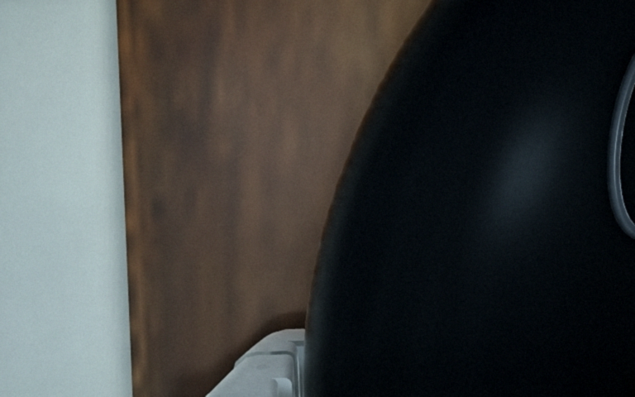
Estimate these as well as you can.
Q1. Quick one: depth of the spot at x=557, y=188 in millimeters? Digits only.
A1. 68

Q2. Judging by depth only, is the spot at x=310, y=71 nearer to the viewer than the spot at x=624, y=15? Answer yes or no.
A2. No

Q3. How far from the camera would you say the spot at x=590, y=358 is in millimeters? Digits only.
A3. 69

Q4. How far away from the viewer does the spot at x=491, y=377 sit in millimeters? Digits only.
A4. 71

